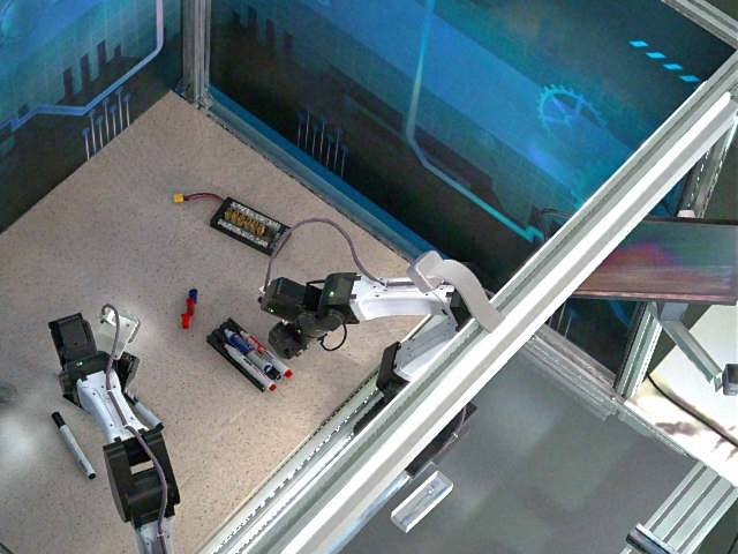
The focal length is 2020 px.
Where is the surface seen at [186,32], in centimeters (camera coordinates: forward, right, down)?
(383.6, -34.7, -46.3)

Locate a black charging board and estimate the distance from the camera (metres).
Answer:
[234, 226], 3.772 metres

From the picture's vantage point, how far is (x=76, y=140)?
3.777 metres

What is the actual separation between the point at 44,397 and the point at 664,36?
1294 millimetres

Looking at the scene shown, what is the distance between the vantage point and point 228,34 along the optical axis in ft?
12.532

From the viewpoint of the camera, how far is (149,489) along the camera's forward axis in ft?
9.930

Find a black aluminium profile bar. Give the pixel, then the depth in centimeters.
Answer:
[217, 336], 363.5 centimeters

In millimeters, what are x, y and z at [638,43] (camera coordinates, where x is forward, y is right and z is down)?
(3038, 405, -351)

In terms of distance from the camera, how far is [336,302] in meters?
3.311

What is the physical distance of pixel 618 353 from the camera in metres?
3.628

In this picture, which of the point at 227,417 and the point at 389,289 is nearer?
the point at 389,289

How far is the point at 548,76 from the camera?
3.240 m

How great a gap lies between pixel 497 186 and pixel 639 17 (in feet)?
2.016

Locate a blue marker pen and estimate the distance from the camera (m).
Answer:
[260,360], 3.593 m

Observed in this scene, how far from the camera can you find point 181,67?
3940 mm

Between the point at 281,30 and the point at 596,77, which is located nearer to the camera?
the point at 596,77

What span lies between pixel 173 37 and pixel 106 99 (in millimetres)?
183

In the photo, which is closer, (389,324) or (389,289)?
(389,289)

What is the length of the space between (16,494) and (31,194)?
1.994ft

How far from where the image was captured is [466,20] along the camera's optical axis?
3.290 meters
